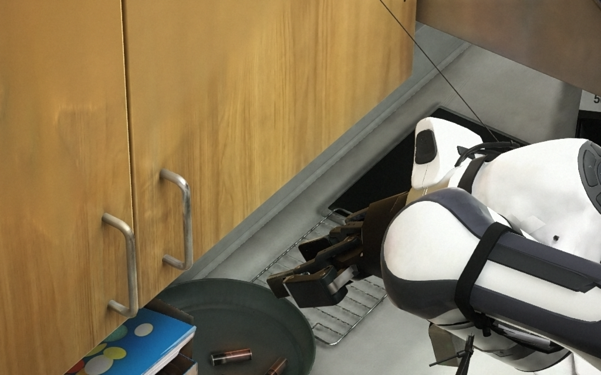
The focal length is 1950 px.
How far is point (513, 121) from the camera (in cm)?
280.7
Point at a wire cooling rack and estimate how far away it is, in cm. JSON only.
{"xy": [352, 327], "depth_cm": 245.6}
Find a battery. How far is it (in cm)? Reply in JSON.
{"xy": [233, 358], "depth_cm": 240.8}
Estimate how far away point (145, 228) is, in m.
1.728
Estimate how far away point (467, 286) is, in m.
1.392
